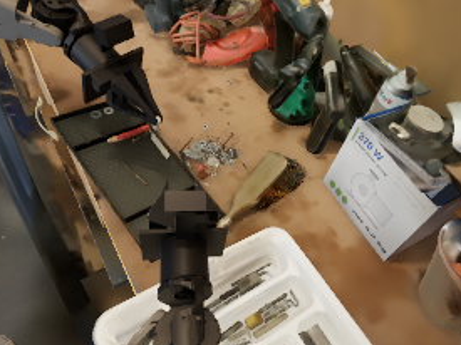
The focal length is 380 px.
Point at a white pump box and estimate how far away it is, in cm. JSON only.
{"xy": [389, 141], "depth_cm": 63.3}
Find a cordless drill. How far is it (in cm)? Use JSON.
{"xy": [299, 9], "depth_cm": 73.3}
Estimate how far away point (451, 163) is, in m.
0.636
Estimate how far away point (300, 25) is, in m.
0.739
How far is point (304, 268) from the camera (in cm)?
60.8
